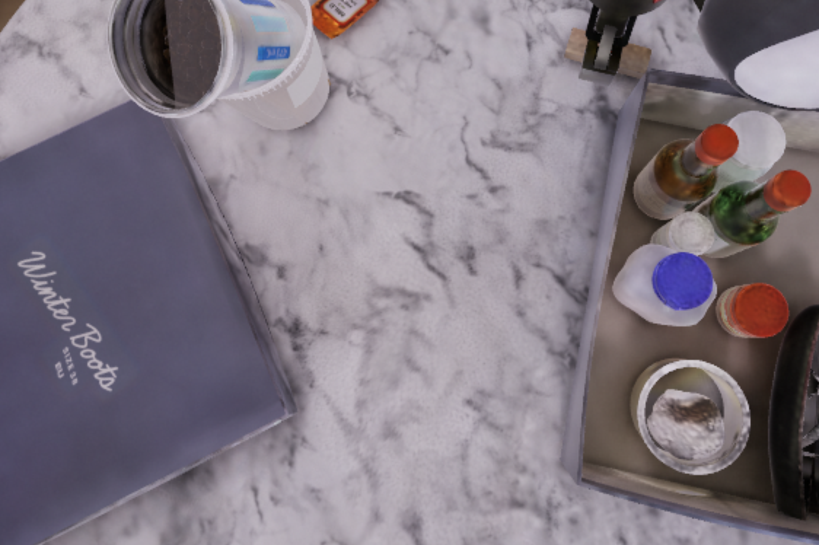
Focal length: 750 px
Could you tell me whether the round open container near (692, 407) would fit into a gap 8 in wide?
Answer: yes
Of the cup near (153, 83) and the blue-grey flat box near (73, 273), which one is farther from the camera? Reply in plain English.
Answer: The blue-grey flat box lies farther out.
